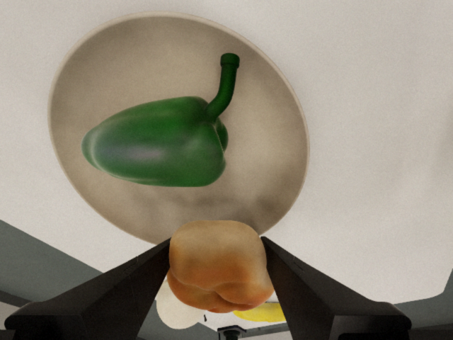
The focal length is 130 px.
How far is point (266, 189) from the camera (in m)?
0.16
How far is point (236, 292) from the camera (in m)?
0.09
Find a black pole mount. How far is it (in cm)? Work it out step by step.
Location: (233, 332)
Edge pixels: (218, 332), (246, 332)
Apparent span = 246 - 218 = 28 px
True span ≈ 8.7 cm
Distance = focal length · true span / apparent span = 130 · 8.7 / 28 = 40.4 cm
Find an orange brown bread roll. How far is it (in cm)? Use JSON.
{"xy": [204, 255], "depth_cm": 9.0}
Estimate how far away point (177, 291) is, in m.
0.10
